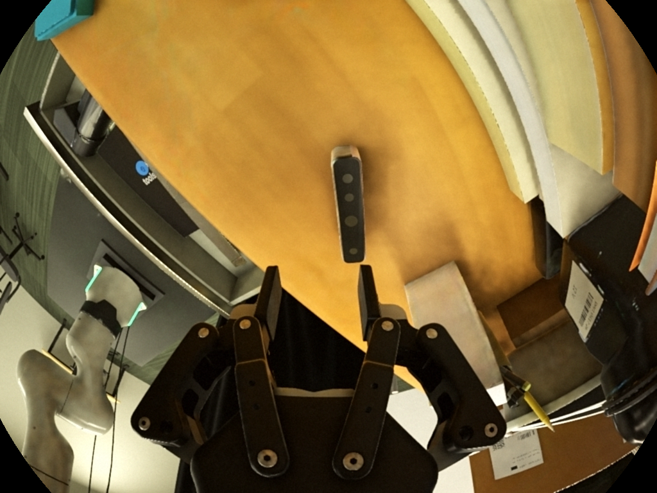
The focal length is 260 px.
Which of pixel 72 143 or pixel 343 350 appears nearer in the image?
pixel 72 143

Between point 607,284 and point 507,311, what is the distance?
0.176 meters

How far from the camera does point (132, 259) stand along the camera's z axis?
48.8 cm

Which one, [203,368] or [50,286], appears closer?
[203,368]

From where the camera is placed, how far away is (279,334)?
109.3 centimetres

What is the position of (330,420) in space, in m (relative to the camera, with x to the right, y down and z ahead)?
(0.001, 0.058, 0.072)

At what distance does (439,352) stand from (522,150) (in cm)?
14.0

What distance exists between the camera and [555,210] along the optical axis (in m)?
0.122

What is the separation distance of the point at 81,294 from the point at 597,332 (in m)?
1.220

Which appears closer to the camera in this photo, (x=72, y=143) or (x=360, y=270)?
(x=360, y=270)

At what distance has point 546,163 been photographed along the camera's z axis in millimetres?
104

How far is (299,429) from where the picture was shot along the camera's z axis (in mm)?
69

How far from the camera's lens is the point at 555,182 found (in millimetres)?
104

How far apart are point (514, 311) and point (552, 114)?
0.808ft

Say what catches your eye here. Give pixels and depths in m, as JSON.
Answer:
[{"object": "book", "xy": [568, 88], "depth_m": 0.054}]

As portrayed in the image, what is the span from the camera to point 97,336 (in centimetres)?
37.2

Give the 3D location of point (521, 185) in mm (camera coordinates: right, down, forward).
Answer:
(138, -43, 143)

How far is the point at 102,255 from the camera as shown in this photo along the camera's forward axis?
1.554ft
